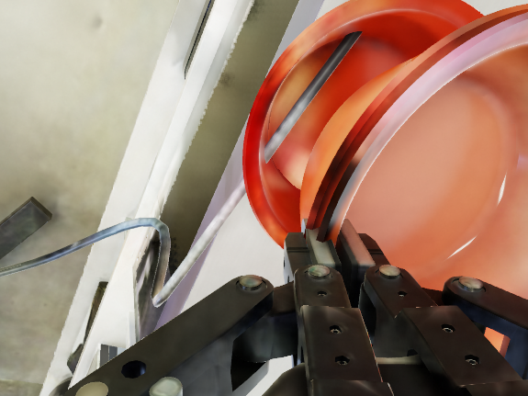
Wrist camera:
- camera-to-spot at (501, 176) distance: 0.23 meters
- gripper lateral delta to the spot at (416, 35): 0.07 meters right
- remaining stroke from the fingertips to the spot at (416, 35): 0.13 meters
- TCP delta to the spot at (261, 56): 0.00 meters left, then 0.04 meters up, then 0.35 meters forward
- side offset from the gripper to the spot at (501, 176): 0.10 meters right
